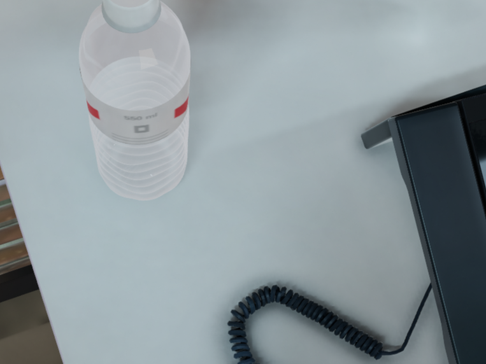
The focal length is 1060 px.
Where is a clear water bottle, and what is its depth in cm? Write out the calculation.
Pixel: (142, 76)
Endpoints: (87, 104), (188, 98)
Size in the image = sqrt((188 - 87)**2 + (104 - 98)**2) = 101 px
Actual size ~ 6.2 cm
Depth = focal length * actual size / size in the image = 1060 * 6.2 / 101 = 65.1 cm
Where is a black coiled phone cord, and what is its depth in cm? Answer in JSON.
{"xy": [292, 303], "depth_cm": 72.6}
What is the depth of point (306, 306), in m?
0.725
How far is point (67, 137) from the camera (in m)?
0.778
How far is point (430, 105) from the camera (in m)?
0.726
